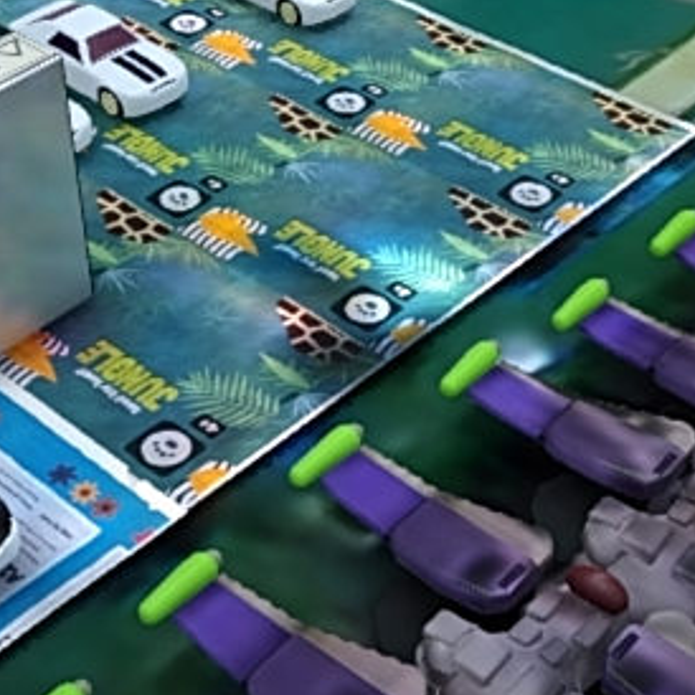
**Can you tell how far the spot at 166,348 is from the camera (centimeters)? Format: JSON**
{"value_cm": 76.6}

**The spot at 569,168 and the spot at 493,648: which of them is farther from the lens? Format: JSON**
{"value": "spot at 569,168"}

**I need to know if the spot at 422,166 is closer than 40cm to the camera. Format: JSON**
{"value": false}

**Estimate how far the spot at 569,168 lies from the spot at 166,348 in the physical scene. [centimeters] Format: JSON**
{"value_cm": 27.7}

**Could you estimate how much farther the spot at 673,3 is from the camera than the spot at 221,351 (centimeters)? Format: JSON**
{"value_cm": 28.3}

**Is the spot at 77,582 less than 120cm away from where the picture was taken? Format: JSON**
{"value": true}

